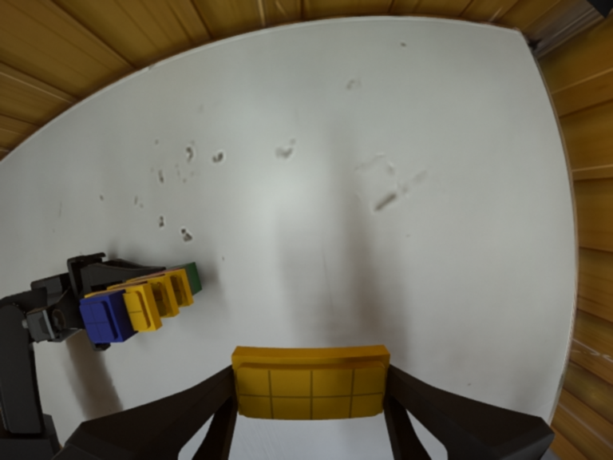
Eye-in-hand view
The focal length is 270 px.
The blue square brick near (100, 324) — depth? 13.1 centimeters.
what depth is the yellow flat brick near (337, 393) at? 9.3 centimeters.
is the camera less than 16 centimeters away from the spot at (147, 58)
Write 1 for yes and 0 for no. 0
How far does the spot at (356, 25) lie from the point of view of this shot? 26.2 centimeters.
